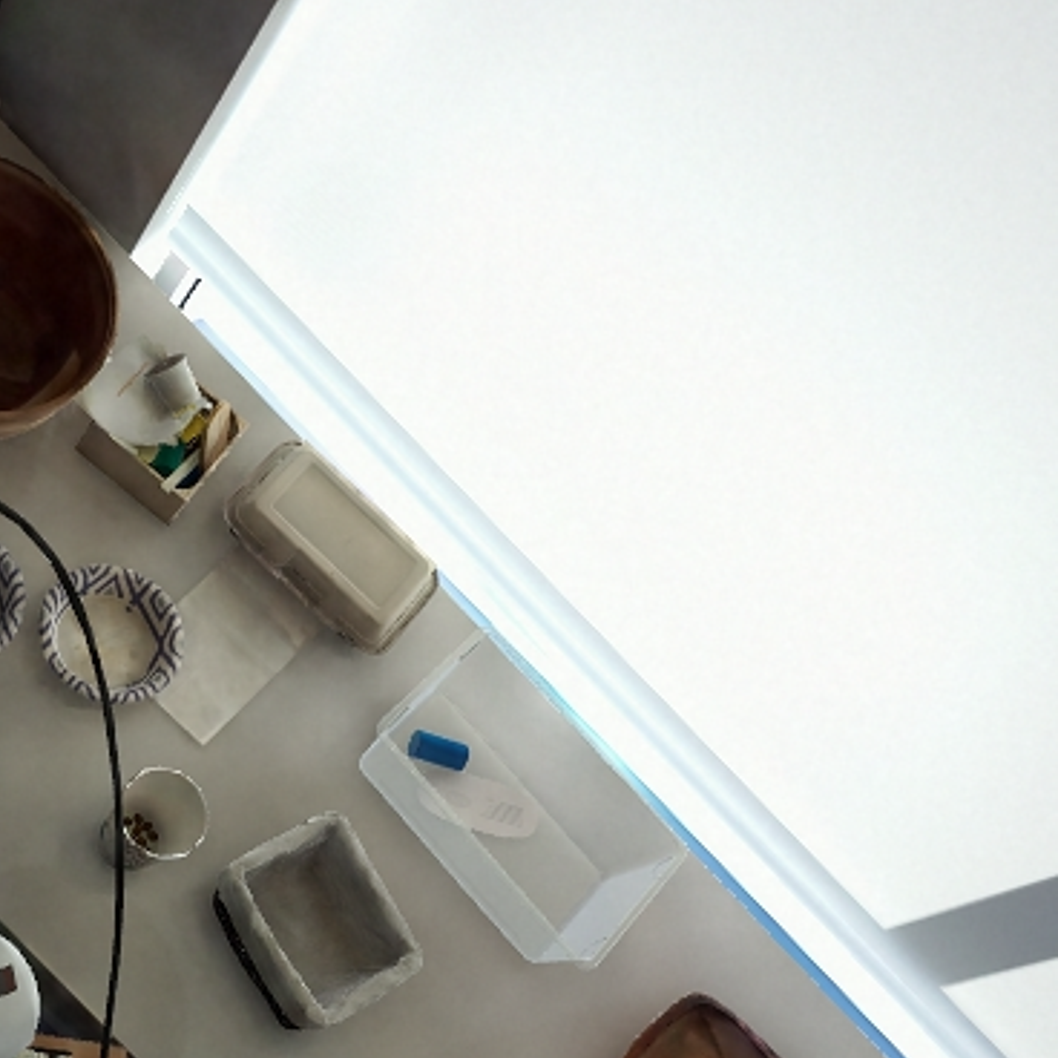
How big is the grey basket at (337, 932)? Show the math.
True size: about 18.4 cm
Opposite edges: (266, 842), (360, 1008)
Apparent size = sqrt((360 - 266)^2 + (1008 - 842)^2) = 191 px
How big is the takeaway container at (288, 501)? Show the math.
True size: about 23.8 cm
Opposite edges: (253, 471), (410, 622)
Apparent size = sqrt((410 - 253)^2 + (622 - 471)^2) = 218 px
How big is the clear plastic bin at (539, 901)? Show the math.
True size: about 33.5 cm
Opposite edges: (417, 687), (629, 927)
Apparent size = sqrt((629 - 417)^2 + (927 - 687)^2) = 320 px
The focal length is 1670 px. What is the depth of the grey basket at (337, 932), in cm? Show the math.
Distance = focal length * true size / apparent size = 1670 * 18.4 / 191 = 160.9 cm
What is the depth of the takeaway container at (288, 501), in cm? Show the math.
Distance = focal length * true size / apparent size = 1670 * 23.8 / 218 = 182.3 cm
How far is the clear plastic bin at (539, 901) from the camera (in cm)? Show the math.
Distance = focal length * true size / apparent size = 1670 * 33.5 / 320 = 174.8 cm
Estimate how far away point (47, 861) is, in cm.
162.6
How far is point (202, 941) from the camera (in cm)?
166.4
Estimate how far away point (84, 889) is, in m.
1.632
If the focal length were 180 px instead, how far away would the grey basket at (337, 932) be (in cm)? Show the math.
Distance = focal length * true size / apparent size = 180 * 18.4 / 191 = 17.3 cm
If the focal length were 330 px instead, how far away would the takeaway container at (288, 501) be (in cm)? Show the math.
Distance = focal length * true size / apparent size = 330 * 23.8 / 218 = 36.0 cm
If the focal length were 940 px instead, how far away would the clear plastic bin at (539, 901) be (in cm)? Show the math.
Distance = focal length * true size / apparent size = 940 * 33.5 / 320 = 98.4 cm
